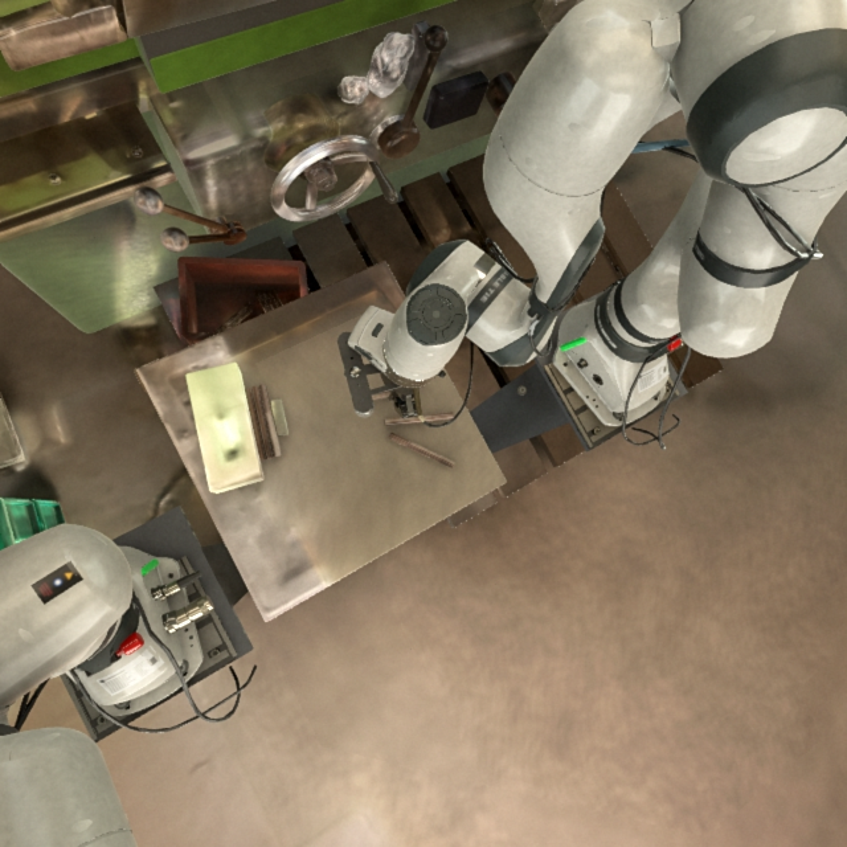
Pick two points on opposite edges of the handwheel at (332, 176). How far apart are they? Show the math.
Real size ≈ 19.3 cm
Opposite edges: (271, 189), (380, 166)
Size in pixels = √((380 - 271)² + (189 - 166)²) = 111 px
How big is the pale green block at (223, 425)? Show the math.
Real size ≈ 19.3 cm
Opposite edges: (211, 368), (237, 486)
Size in pixels = √((237 - 211)² + (486 - 368)²) = 121 px
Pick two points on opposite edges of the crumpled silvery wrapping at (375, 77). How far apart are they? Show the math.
Real size ≈ 14.4 cm
Opposite edges: (350, 103), (414, 39)
Size in pixels = √((414 - 350)² + (103 - 39)²) = 91 px
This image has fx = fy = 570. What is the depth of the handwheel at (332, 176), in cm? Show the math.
Distance from the camera = focal length × real size / size in pixels = 570 × 19.3 / 111 = 99.1 cm
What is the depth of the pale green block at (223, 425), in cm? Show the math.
Distance from the camera = focal length × real size / size in pixels = 570 × 19.3 / 121 = 90.9 cm
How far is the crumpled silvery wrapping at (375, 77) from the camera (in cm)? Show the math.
Distance from the camera = focal length × real size / size in pixels = 570 × 14.4 / 91 = 90.2 cm
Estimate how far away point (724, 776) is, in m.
1.74
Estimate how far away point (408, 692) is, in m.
1.60
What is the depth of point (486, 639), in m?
1.67
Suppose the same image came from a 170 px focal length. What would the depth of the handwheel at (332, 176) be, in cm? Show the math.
Distance from the camera = focal length × real size / size in pixels = 170 × 19.3 / 111 = 29.6 cm
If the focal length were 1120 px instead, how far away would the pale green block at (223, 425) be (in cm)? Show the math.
Distance from the camera = focal length × real size / size in pixels = 1120 × 19.3 / 121 = 178.6 cm
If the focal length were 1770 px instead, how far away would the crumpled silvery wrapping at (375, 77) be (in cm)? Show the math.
Distance from the camera = focal length × real size / size in pixels = 1770 × 14.4 / 91 = 280.1 cm
